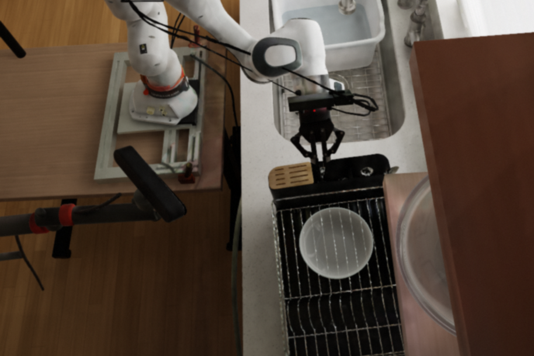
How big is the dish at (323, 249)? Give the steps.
Real size ≈ 17.5 cm
Opposite edges: (310, 268), (361, 217)
Size in pixels = √((361 - 310)² + (268 - 217)²) = 72 px
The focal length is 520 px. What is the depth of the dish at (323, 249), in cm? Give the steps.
Depth = focal length · real size / size in pixels = 520 · 17.5 / 72 = 126.4 cm
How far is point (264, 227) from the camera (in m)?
1.445
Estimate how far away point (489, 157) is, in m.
0.536
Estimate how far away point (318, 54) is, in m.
1.181
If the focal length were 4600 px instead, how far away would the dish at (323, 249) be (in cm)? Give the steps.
Depth = focal length · real size / size in pixels = 4600 · 17.5 / 72 = 1118.1 cm
